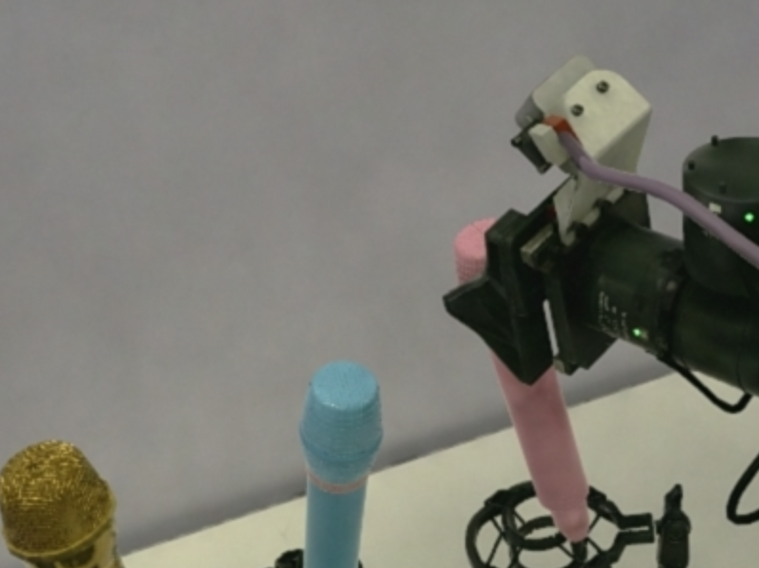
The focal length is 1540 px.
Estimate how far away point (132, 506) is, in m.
1.21
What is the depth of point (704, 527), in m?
1.23
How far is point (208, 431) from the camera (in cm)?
120.1
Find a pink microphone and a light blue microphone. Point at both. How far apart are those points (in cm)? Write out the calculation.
Pink microphone: pixel (552, 426), depth: about 89.3 cm
Light blue microphone: pixel (336, 488), depth: about 84.4 cm
Difference in the image plane: about 12.7 cm
Depth difference = 89.3 - 84.4 = 4.9 cm
Distance = sqrt(difference in the image plane^2 + depth difference^2) = sqrt(12.7^2 + 4.9^2) = 13.6 cm
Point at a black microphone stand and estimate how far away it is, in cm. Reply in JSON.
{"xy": [677, 546], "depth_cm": 97.5}
